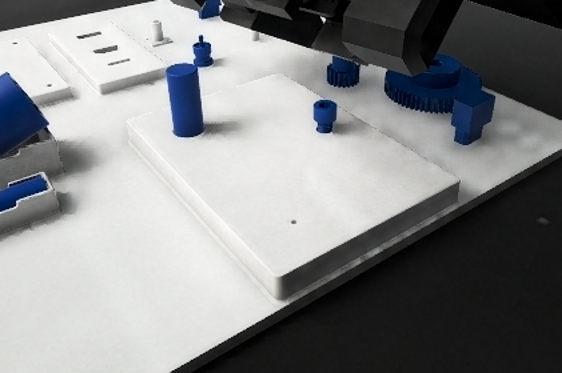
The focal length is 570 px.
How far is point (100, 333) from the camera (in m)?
0.205
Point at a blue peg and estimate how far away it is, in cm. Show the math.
Pixel: (180, 77)
Opposite edges: (180, 62), (189, 137)
Span in the image = √((189 - 180)² + (137 - 62)²) = 76 px
Physical span ≈ 3.9 cm
Distance = focal length · physical span / span in the image = 570 · 3.9 / 76 = 29.2 cm
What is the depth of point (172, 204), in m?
0.270
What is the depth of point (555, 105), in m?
0.370
